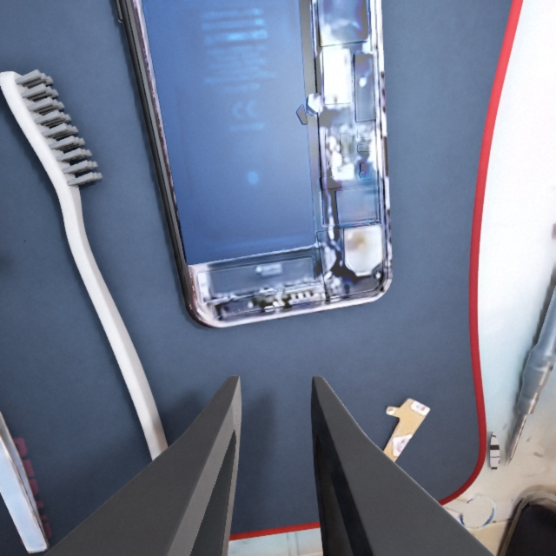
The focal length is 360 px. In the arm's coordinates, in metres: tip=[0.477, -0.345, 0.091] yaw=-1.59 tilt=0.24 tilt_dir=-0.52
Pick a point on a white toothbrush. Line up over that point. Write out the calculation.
White toothbrush: pixel (34, 95)
Spot straight below the gripper: (266, 340)
Error right in the picture ≈ -0.069 m
Error up in the picture ≈ 0.087 m
Picture right, in the arm's axes = (cos(yaw), sin(yaw)) = (cos(-1.59), sin(-1.59)) = (-0.019, -1.000)
Picture up, in the arm's axes = (-sin(yaw), cos(yaw)) = (1.000, -0.019)
Move = error right * picture right + error up * picture up = -0.069 * (-0.019, -1.000) + 0.087 * (1.000, -0.019) = (0.088, 0.067) m
New position = tip + move = (0.477, -0.345) + (0.088, 0.067) = (0.565, -0.278) m
Length of the move = sqrt(0.088^2 + 0.067^2) = 0.111 m
Lined up before moving (within 0.02 m)? 0.111 >= 0.02, so no
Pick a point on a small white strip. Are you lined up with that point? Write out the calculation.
Small white strip: pixel (493, 463)
Spot straight below the gripper: (266, 340)
Error right in the picture ≈ 0.109 m
Error up in the picture ≈ -0.072 m
Picture right, in the arm's axes = (cos(yaw), sin(yaw)) = (cos(-1.59), sin(-1.59)) = (-0.019, -1.000)
Picture up, in the arm's axes = (-sin(yaw), cos(yaw)) = (1.000, -0.019)
Move = error right * picture right + error up * picture up = 0.109 * (-0.019, -1.000) + (-0.072) * (1.000, -0.019) = (-0.074, -0.108) m
New position = tip + move = (0.477, -0.345) + (-0.074, -0.108) = (0.403, -0.453) m
Length of the move = sqrt((-0.074)^2 + (-0.108)^2) = 0.131 m
Lined up (within 0.02 m)? 0.131 >= 0.02, so no
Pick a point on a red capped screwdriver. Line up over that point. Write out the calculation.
Red capped screwdriver: pixel (546, 361)
Spot straight below the gripper: (266, 340)
Error right in the picture ≈ 0.119 m
Error up in the picture ≈ -0.013 m
Picture right, in the arm's axes = (cos(yaw), sin(yaw)) = (cos(-1.59), sin(-1.59)) = (-0.019, -1.000)
Picture up, in the arm's axes = (-sin(yaw), cos(yaw)) = (1.000, -0.019)
Move = error right * picture right + error up * picture up = 0.119 * (-0.019, -1.000) + (-0.013) * (1.000, -0.019) = (-0.015, -0.119) m
New position = tip + move = (0.477, -0.345) + (-0.015, -0.119) = (0.462, -0.464) m
Length of the move = sqrt((-0.015)^2 + (-0.119)^2) = 0.120 m
Lined up before moving (within 0.02 m)? 0.120 >= 0.02, so no
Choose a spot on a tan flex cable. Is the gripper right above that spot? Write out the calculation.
Tan flex cable: pixel (409, 414)
Spot straight below the gripper: (266, 340)
Error right in the picture ≈ 0.062 m
Error up in the picture ≈ -0.038 m
Picture right, in the arm's axes = (cos(yaw), sin(yaw)) = (cos(-1.59), sin(-1.59)) = (-0.019, -1.000)
Picture up, in the arm's axes = (-sin(yaw), cos(yaw)) = (1.000, -0.019)
Move = error right * picture right + error up * picture up = 0.062 * (-0.019, -1.000) + (-0.038) * (1.000, -0.019) = (-0.039, -0.061) m
New position = tip + move = (0.477, -0.345) + (-0.039, -0.061) = (0.438, -0.406) m
Length of the move = sqrt((-0.039)^2 + (-0.061)^2) = 0.072 m
Lined up (within 0.02 m)? 0.072 >= 0.02, so no
